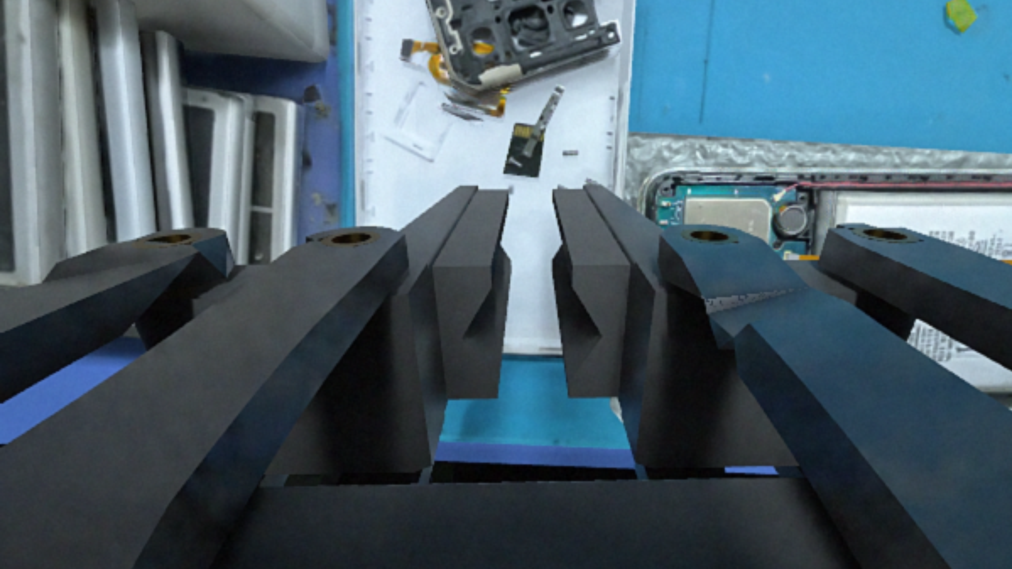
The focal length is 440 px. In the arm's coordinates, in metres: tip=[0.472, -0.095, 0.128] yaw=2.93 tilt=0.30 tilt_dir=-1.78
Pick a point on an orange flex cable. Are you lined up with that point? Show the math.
Orange flex cable: pixel (424, 53)
Spot straight below the gripper: (531, 236)
Gap right in the picture ≈ -0.030 m
Gap up in the picture ≈ 0.052 m
Picture right, in the arm's axes = (cos(yaw), sin(yaw)) = (cos(2.93), sin(2.93)) = (-0.978, 0.210)
Picture up, in the arm's axes = (-sin(yaw), cos(yaw)) = (-0.210, -0.978)
Move = gap right * picture right + gap up * picture up = -0.030 * (-0.978, 0.210) + 0.052 * (-0.210, -0.978) = (0.018, -0.057) m
New position = tip + move = (0.472, -0.095) + (0.018, -0.057) = (0.490, -0.152) m
Length of the move = sqrt(0.018^2 + (-0.057)^2) = 0.060 m
Lined up (within 0.02 m)? 0.060 >= 0.02, so no
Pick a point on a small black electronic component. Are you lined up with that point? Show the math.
Small black electronic component: pixel (524, 134)
Spot straight below the gripper: (531, 236)
Gap right in the picture ≈ -0.001 m
Gap up in the picture ≈ 0.030 m
Picture right, in the arm's axes = (cos(yaw), sin(yaw)) = (cos(2.93), sin(2.93)) = (-0.978, 0.210)
Picture up, in the arm's axes = (-sin(yaw), cos(yaw)) = (-0.210, -0.978)
Move = gap right * picture right + gap up * picture up = -0.001 * (-0.978, 0.210) + 0.030 * (-0.210, -0.978) = (-0.005, -0.030) m
New position = tip + move = (0.472, -0.095) + (-0.005, -0.030) = (0.467, -0.125) m
Length of the move = sqrt((-0.005)^2 + (-0.030)^2) = 0.030 m
Lined up (within 0.02 m)? 0.030 >= 0.02, so no
